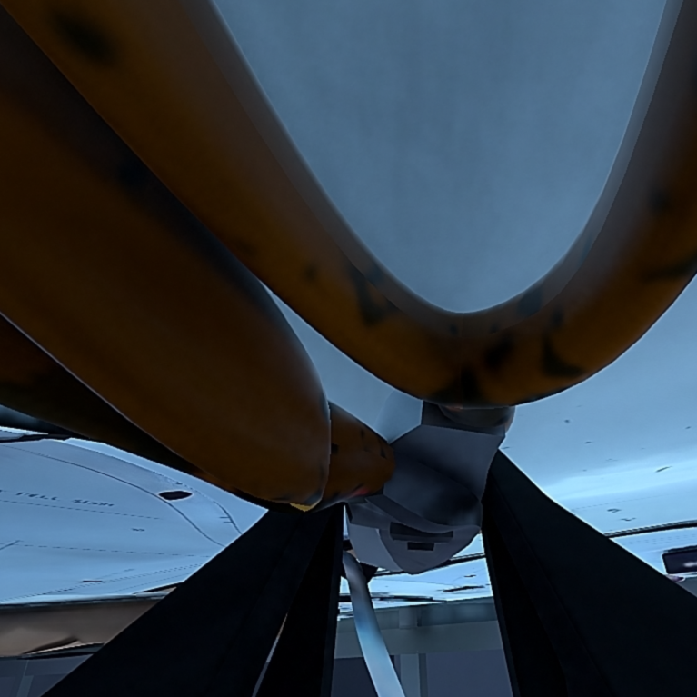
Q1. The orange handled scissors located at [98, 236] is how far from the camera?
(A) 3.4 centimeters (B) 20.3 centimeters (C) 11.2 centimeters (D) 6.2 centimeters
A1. A

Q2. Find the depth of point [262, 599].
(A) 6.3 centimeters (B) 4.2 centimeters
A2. A

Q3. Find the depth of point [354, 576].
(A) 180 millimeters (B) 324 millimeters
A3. B

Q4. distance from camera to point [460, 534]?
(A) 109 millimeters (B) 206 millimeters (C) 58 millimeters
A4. A

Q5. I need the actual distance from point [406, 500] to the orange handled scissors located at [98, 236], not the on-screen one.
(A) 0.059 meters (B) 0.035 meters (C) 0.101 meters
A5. A

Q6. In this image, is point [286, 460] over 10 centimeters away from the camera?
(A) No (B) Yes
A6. A

